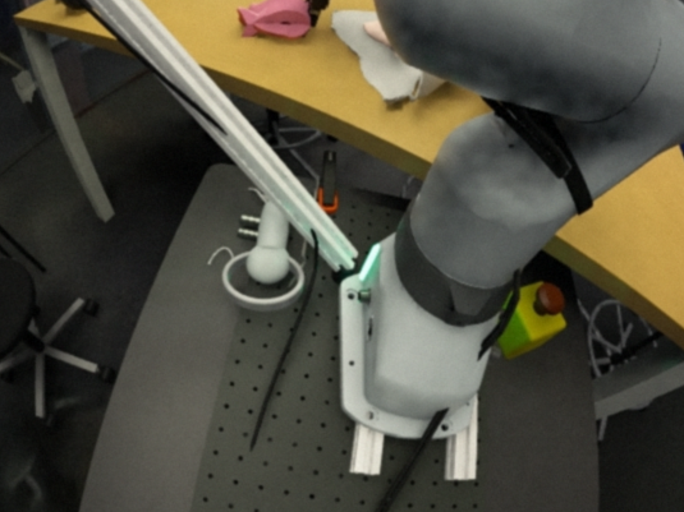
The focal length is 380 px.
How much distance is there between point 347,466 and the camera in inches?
13.30

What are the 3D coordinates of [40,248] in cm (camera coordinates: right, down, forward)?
(-136.0, -3.7, 131.1)

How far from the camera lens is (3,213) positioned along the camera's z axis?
136.5 centimetres

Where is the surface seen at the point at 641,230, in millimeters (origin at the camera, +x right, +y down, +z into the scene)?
(464, -40, 453)

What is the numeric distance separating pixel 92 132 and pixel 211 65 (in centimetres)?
183.3

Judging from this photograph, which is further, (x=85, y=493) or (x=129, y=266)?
(x=129, y=266)

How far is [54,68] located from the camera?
84.3cm

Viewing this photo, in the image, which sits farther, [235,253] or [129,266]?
[129,266]

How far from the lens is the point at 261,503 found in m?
0.302

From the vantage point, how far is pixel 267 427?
34.9cm

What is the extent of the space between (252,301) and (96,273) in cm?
131.3

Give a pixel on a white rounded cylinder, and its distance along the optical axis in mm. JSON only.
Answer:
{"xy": [269, 257], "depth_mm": 423}

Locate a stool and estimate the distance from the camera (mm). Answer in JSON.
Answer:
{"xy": [0, 310], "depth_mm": 716}

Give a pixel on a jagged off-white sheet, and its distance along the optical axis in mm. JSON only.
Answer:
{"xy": [400, 77], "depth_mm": 533}

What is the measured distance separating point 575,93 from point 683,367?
1.864ft

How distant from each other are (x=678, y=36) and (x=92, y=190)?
168.2cm

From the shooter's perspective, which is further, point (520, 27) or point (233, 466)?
point (233, 466)

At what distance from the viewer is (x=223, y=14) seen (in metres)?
0.618

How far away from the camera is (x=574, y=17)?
0.106 meters

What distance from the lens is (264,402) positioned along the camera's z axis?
356 millimetres
